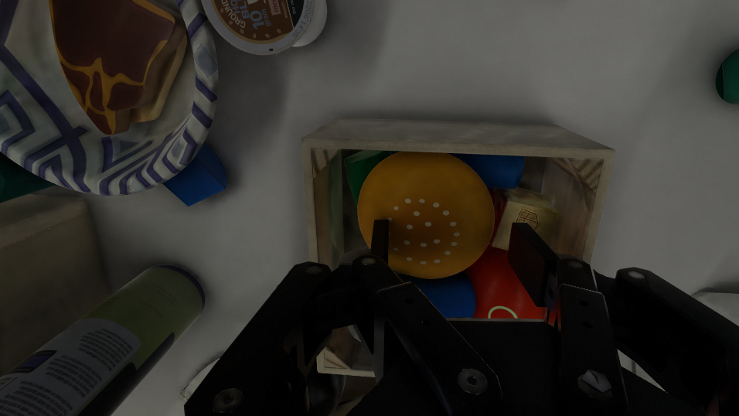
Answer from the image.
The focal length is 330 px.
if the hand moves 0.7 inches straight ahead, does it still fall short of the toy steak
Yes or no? yes
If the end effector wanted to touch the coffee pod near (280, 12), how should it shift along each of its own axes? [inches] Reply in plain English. Your fingertips get to the coffee pod near (280, 12) if you move the hand 3.0 inches left, 4.0 inches up and 0.2 inches forward.
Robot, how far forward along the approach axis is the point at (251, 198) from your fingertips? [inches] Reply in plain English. Depth-wise, along the approach, the point at (251, 198) lies in front of the fingers by 2.2 inches.
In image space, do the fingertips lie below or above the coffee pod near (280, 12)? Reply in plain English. In the image, the fingertips are below the coffee pod near (280, 12).
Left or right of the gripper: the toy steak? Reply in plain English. From the hand's current position, the toy steak is to the left.
